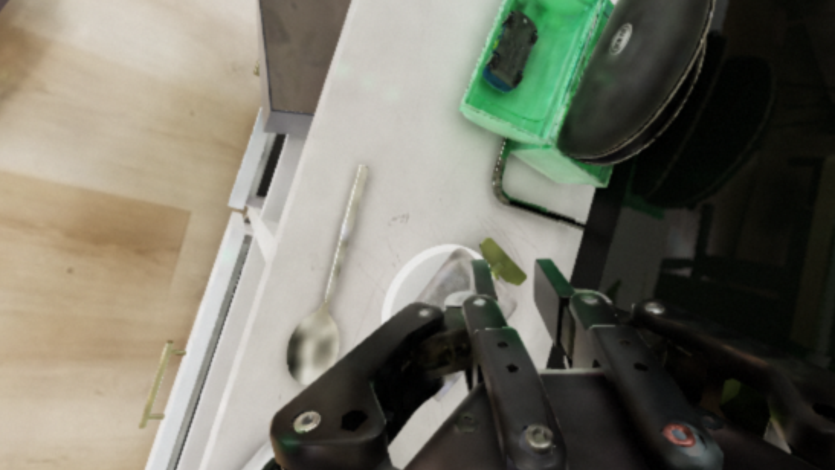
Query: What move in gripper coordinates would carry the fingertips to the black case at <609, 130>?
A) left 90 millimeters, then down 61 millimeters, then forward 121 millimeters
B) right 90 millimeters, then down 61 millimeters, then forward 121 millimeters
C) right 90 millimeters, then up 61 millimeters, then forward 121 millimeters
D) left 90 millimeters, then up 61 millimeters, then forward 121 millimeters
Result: C
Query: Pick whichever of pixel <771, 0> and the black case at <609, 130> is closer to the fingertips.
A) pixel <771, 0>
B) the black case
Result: B
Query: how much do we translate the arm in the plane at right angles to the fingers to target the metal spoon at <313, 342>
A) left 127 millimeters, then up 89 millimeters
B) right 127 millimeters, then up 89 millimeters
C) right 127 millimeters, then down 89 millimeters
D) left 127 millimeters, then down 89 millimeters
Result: D
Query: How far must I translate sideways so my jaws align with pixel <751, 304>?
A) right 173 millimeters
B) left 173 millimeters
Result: A
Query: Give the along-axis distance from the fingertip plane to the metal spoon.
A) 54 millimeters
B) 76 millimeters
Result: B
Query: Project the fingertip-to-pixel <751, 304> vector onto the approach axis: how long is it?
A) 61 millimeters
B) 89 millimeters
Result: A
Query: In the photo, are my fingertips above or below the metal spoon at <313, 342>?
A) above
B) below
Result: A
